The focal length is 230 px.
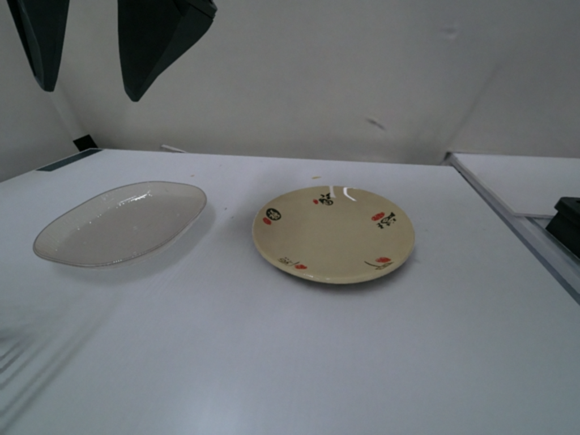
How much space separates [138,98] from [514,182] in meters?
0.447

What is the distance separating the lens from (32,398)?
0.133 m

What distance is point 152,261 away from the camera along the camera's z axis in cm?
22.0

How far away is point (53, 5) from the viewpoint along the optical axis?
0.101 meters

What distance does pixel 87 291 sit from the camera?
0.634 ft

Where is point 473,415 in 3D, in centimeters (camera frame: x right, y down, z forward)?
(9.6, 10.4, 12.3)

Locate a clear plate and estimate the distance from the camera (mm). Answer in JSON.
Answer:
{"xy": [149, 229], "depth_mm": 256}

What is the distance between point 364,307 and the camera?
0.577ft

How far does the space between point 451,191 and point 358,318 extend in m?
0.245

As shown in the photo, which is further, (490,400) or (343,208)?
(343,208)

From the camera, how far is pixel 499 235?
239 millimetres

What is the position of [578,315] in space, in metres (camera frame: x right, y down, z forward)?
(0.204, 0.070, 0.167)

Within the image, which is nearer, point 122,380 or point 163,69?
point 122,380

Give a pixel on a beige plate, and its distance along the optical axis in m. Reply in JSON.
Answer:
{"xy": [331, 217], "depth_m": 0.265}

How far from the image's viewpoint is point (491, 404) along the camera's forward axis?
0.415 ft

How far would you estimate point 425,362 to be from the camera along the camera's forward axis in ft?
0.473

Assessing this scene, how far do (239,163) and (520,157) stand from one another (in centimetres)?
47.8

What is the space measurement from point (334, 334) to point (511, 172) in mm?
384

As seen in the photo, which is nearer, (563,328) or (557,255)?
(563,328)
